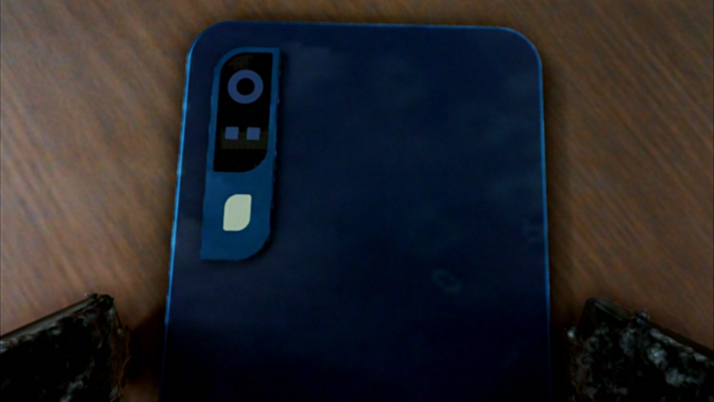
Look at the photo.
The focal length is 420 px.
[request] Depth reading at the spot at 286,314? I need it in inches.
[reply] 3.3 in
[request] From this vantage point, how far off is the spot at 577,21? I need it in inches.
[reply] 3.9 in
[request] Give the 3D distance separating the spot at 577,21 and the spot at 286,314. I need it in inches.
[reply] 3.7 in
[request] The spot at 606,92 — depth? I need it in inches.
[reply] 3.8 in
[request] How far does the spot at 577,247 lie from the point of view of this shot? I need it in inches.
[reply] 3.6 in
[request] What's the range from the camera to the spot at 146,131? I need it in inches.
[reply] 3.8 in
[request] Estimate the camera's range to the spot at 129,172. I need it in inches.
[reply] 3.7 in
[request] The spot at 549,133 — depth? I need it in inches.
[reply] 3.8 in
